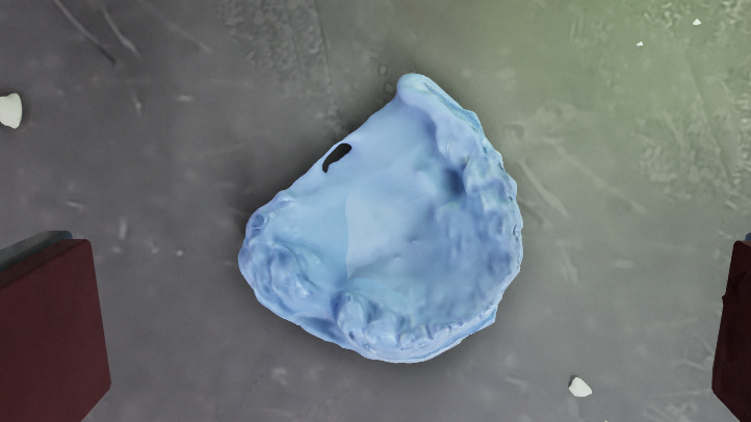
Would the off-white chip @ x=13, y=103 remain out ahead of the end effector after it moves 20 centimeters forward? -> No
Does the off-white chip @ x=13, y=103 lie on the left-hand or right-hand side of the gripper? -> Left
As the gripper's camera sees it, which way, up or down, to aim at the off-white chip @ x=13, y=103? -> Up
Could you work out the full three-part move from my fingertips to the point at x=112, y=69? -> Left: 8.7 centimeters, up: 2.9 centimeters, forward: 11.2 centimeters
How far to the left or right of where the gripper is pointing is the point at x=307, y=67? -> Left: 2.9 centimeters
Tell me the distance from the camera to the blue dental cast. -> 15.9 centimeters
